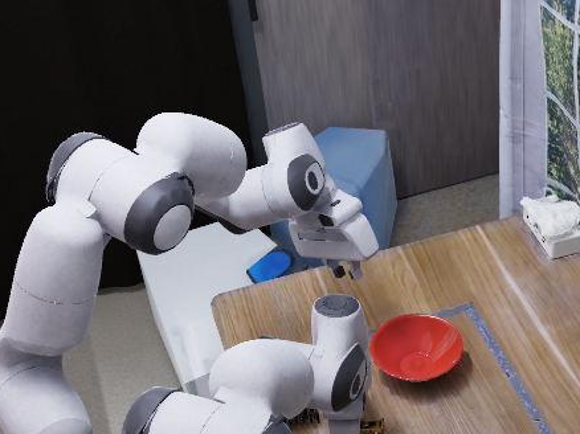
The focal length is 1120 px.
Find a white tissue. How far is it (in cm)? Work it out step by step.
Location: (555, 212)
Opposite edges: (528, 216), (579, 220)
Span in the image = sqrt((579 - 528)^2 + (220 - 216)^2) = 51 px
Real span: about 9.8 cm
Distance from the camera = focal length * real span / span in the image = 1120 * 9.8 / 51 = 215.2 cm
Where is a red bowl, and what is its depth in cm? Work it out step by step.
Location: (407, 343)
Opposite edges: (369, 347), (463, 347)
Span in the image = 463 - 369 = 94 px
Real span: about 16.4 cm
Distance from the camera = focal length * real span / span in the image = 1120 * 16.4 / 94 = 195.4 cm
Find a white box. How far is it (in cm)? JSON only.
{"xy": [567, 246], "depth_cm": 216.8}
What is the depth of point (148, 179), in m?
1.448
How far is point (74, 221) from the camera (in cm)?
143.0
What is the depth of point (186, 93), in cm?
314.6
